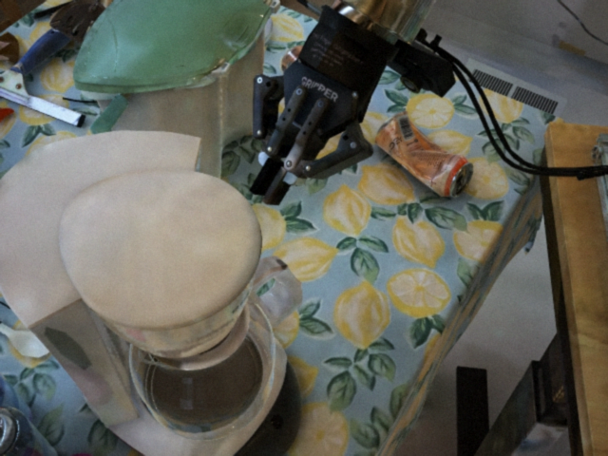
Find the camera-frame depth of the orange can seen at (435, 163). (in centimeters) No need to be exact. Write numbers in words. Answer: ninety-four centimetres
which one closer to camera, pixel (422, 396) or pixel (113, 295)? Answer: pixel (113, 295)
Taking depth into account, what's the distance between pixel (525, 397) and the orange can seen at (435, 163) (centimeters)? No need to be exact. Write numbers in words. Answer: thirty-eight centimetres
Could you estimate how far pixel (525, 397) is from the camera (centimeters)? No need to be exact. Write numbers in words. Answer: one hundred one centimetres
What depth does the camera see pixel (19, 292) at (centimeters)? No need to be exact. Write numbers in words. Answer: fifty-two centimetres
